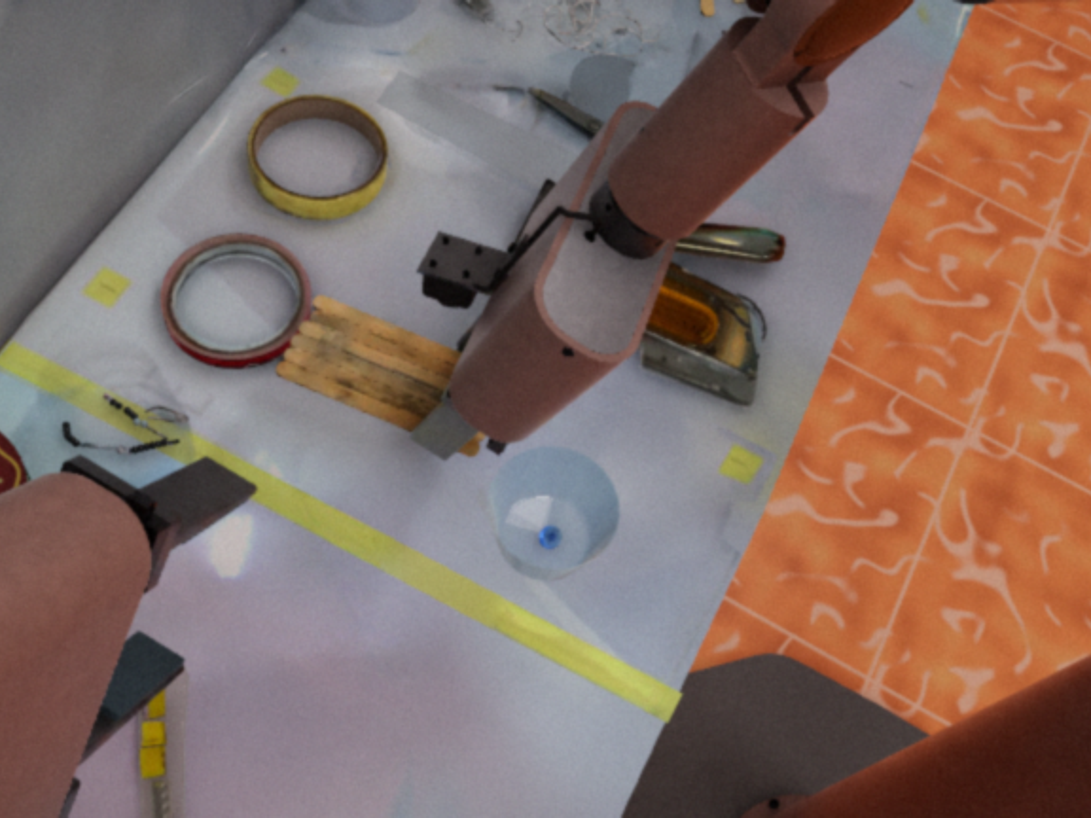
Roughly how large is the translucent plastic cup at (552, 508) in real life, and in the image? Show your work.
Physical size ~ 7.2 cm
Edge pixels: (523, 450), (581, 566)
Size in pixels = sqrt((581 - 523)**2 + (566 - 450)**2) = 130 px
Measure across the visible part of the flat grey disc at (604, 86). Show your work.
Physical size ~ 3.8 cm
Edge pixels: (570, 78), (625, 92)
Size in pixels = sqrt((625 - 570)**2 + (92 - 78)**2) = 57 px
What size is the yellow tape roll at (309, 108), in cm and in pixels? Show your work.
Physical size ~ 8.4 cm
Edge pixels: (248, 157), (387, 157)
Size in pixels = 387 - 248 = 139 px
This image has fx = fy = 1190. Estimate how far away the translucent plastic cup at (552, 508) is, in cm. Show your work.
Depth = focal length * physical size / size in pixels = 1190 * 7.2 / 130 = 65.9 cm
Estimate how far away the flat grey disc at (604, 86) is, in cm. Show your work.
Depth = focal length * physical size / size in pixels = 1190 * 3.8 / 57 = 79.3 cm
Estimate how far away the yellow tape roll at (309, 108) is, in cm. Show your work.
Depth = focal length * physical size / size in pixels = 1190 * 8.4 / 139 = 71.9 cm
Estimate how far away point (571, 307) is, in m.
0.46
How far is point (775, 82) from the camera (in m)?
0.41
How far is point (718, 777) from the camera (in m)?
1.32
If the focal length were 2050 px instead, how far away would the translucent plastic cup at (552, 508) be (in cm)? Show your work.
Depth = focal length * physical size / size in pixels = 2050 * 7.2 / 130 = 113.5 cm
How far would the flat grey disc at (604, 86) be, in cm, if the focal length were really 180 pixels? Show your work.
Depth = focal length * physical size / size in pixels = 180 * 3.8 / 57 = 12.0 cm
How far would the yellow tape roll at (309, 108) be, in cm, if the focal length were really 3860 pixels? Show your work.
Depth = focal length * physical size / size in pixels = 3860 * 8.4 / 139 = 233.3 cm
